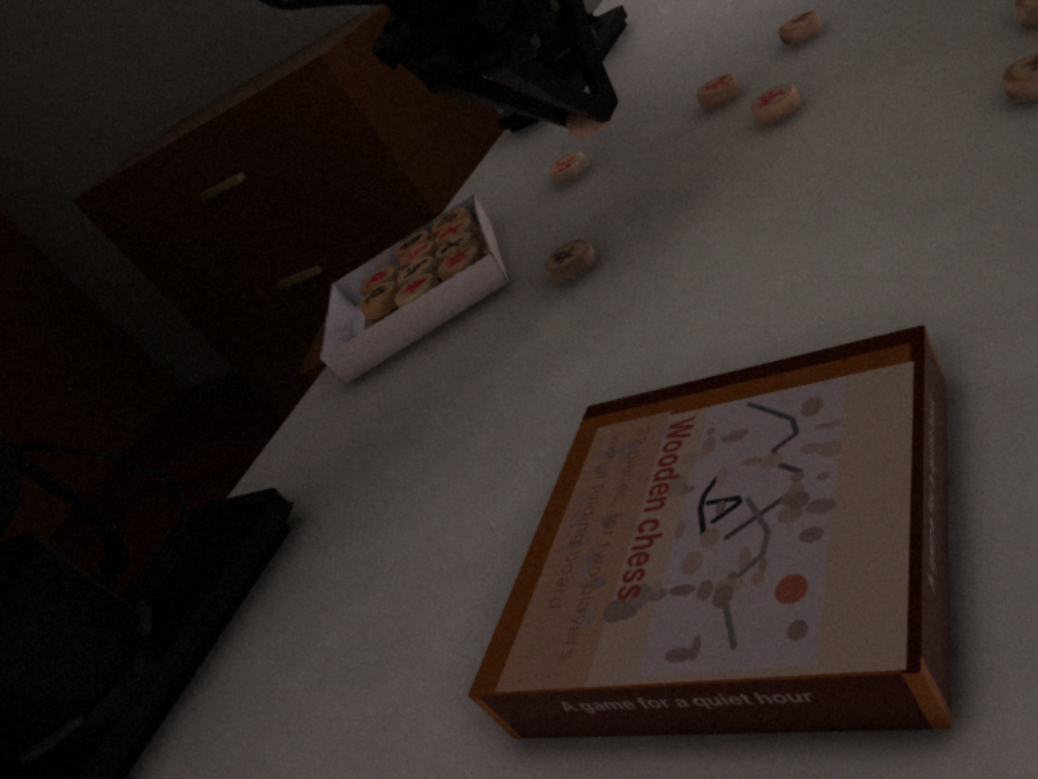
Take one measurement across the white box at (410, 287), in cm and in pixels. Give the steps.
Physical size ≈ 11.8 cm
Edges: (321, 345), (494, 235)
Apparent size = √((494 − 321)² + (345 − 235)²) = 205 px
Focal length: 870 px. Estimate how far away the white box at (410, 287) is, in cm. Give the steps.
Distance = focal length × physical size ÷ apparent size = 870 × 11.8 ÷ 205 = 50.1 cm
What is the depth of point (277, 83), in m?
1.760
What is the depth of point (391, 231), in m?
1.952
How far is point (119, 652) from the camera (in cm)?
31.9
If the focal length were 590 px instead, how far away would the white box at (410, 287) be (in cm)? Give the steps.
Distance = focal length × physical size ÷ apparent size = 590 × 11.8 ÷ 205 = 34.0 cm
